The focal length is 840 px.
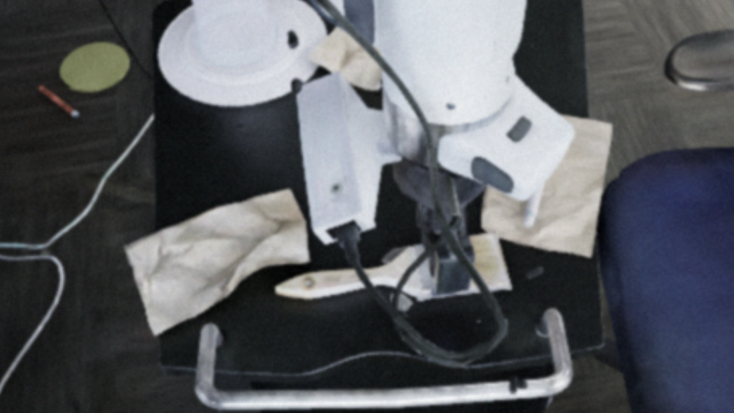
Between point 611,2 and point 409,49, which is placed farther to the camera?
point 611,2

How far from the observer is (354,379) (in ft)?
3.316

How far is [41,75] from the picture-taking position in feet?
6.480

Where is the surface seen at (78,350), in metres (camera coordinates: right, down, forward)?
(-0.525, 0.262, 1.538)

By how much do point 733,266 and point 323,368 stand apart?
0.584 meters

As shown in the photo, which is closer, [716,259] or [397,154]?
[397,154]

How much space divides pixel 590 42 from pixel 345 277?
140.5 centimetres

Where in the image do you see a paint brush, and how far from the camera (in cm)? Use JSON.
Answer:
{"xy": [300, 285], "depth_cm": 74.6}

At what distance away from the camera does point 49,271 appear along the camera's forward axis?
1.644 m

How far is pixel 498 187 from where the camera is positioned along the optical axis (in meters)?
0.553

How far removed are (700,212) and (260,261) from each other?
0.621 metres

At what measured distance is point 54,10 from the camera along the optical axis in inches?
83.20

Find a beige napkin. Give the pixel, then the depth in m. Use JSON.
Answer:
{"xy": [174, 284], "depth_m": 0.762}

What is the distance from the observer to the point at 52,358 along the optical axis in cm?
153.0

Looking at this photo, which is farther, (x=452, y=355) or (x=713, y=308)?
(x=713, y=308)

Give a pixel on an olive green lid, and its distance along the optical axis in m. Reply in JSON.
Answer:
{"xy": [91, 68], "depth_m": 1.967}

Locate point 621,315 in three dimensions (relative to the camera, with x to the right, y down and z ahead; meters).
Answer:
(0.309, 0.132, 1.018)

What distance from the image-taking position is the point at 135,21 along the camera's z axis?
2.075m

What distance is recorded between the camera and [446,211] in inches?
24.49

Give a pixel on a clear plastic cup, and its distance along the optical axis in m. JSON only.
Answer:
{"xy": [217, 5], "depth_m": 0.862}

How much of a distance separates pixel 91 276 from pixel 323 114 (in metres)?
1.162
